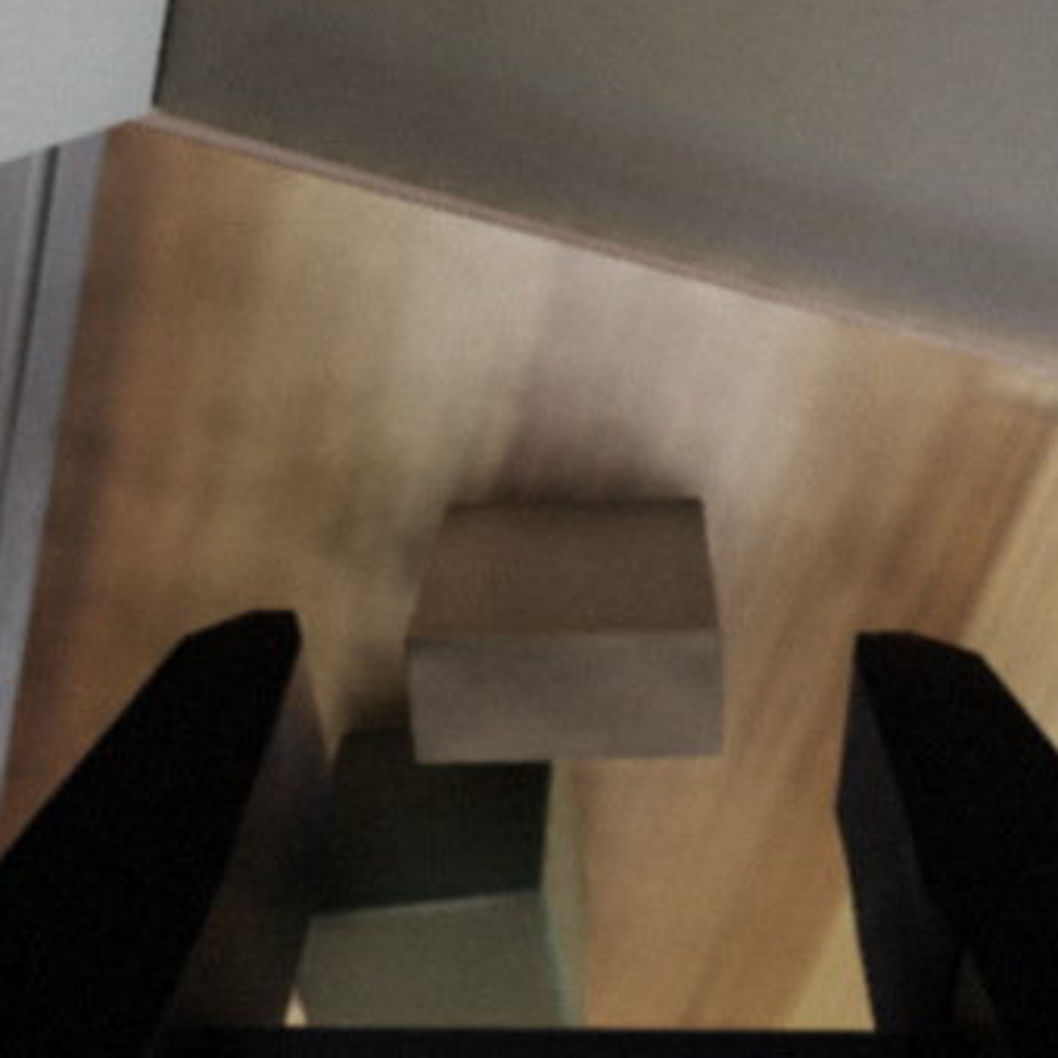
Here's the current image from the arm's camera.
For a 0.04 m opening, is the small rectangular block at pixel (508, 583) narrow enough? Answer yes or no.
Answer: yes
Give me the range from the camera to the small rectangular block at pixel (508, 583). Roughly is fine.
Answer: around 0.12 m
